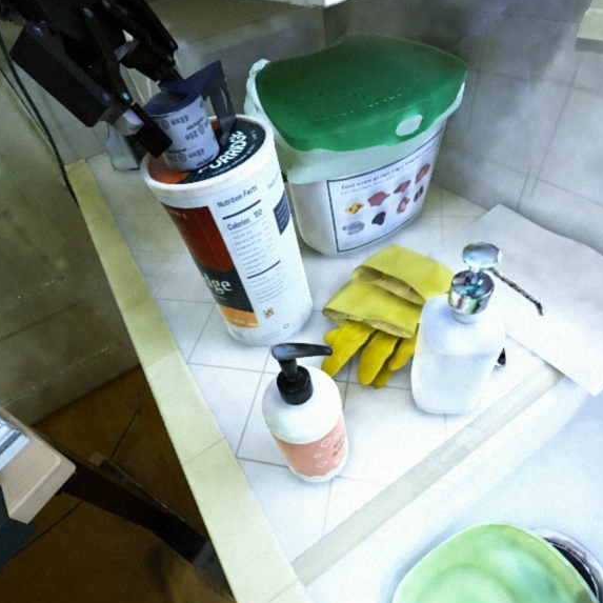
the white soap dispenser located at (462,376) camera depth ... 33.1 centimetres
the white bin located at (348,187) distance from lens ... 48.9 centimetres
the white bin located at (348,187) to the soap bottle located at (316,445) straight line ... 32.9 centimetres
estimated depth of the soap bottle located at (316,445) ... 30.0 centimetres
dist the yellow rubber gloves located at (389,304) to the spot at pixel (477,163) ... 29.9 centimetres
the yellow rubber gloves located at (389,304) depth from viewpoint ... 45.8 centimetres
